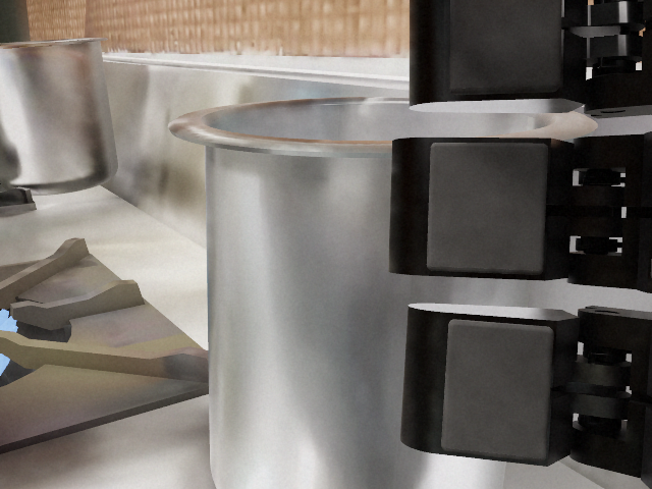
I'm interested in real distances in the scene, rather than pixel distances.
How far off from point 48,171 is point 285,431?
2.682ft

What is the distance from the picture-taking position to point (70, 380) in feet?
1.603

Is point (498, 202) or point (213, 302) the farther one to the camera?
point (213, 302)

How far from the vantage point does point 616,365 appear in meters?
0.135

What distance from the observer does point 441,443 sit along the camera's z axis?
0.433ft

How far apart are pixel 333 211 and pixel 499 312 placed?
141mm

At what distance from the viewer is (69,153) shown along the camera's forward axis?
3.294ft

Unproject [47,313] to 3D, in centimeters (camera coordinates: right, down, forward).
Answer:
(-24.3, 6.0, 58.1)

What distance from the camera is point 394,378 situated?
289 mm

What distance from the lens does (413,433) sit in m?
0.136

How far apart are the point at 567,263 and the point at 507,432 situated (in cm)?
3.8

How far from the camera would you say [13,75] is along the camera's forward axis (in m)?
0.949

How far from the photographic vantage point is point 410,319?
0.139 meters

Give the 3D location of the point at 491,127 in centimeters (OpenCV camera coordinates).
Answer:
(9.6, -6.8, 38.6)

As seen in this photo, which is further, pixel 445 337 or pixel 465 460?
pixel 465 460

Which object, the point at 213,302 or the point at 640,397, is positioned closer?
the point at 640,397

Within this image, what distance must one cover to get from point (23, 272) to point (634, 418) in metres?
0.646
